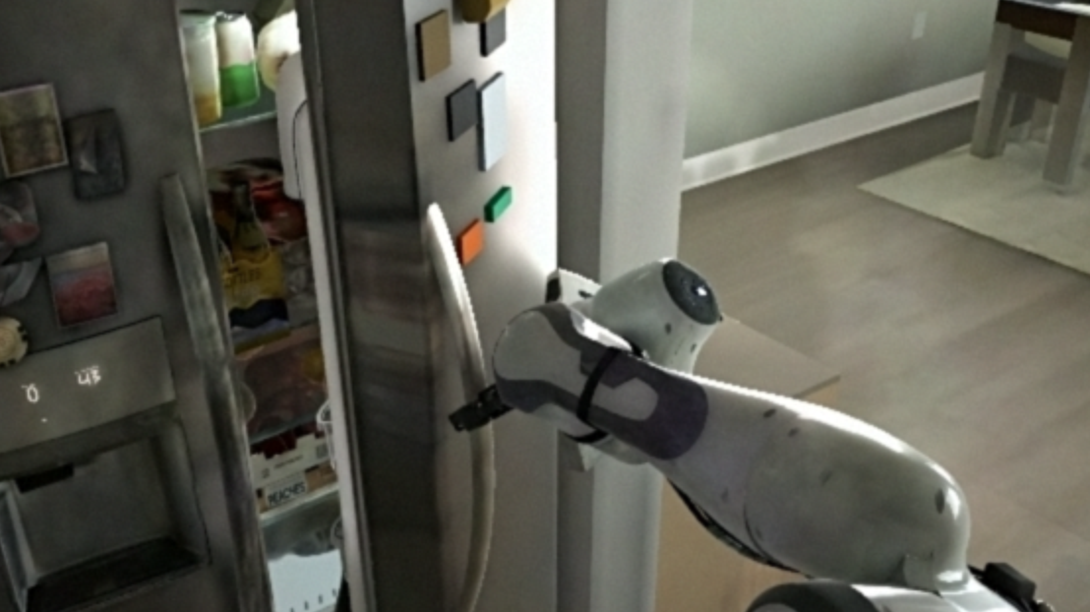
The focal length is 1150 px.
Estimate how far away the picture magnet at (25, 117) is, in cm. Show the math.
Real size ≈ 8.6 cm
Endpoints: (19, 88), (37, 171)
Size in the image = sqrt((37 - 19)^2 + (171 - 88)^2) = 85 px
Depth = focal length * real size / size in the image = 1150 * 8.6 / 85 = 116.4 cm
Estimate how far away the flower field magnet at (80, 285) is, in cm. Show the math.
Real size ≈ 6.8 cm
Endpoints: (51, 291), (113, 279)
Size in the image = sqrt((113 - 51)^2 + (291 - 279)^2) = 63 px
Depth = focal length * real size / size in the image = 1150 * 6.8 / 63 = 124.1 cm
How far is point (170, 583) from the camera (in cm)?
148.8
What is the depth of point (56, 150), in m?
1.185
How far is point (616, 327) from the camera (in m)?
1.026
